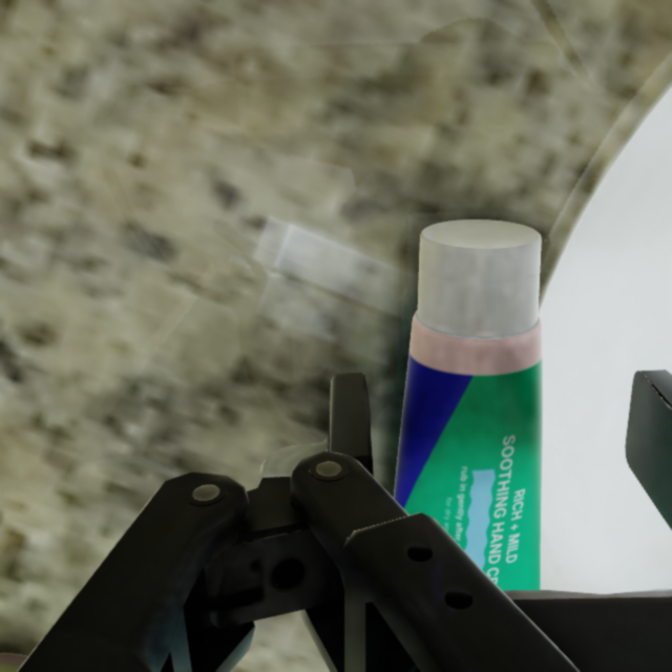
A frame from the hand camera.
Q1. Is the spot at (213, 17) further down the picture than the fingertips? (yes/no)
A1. no

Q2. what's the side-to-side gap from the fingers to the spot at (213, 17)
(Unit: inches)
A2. left 2 in

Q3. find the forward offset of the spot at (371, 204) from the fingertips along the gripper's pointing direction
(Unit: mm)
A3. 9 mm

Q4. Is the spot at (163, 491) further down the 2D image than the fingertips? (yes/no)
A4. yes

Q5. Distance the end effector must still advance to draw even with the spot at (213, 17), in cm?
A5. 1 cm

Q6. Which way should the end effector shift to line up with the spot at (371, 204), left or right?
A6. left

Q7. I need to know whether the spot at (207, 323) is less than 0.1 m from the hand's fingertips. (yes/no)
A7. yes

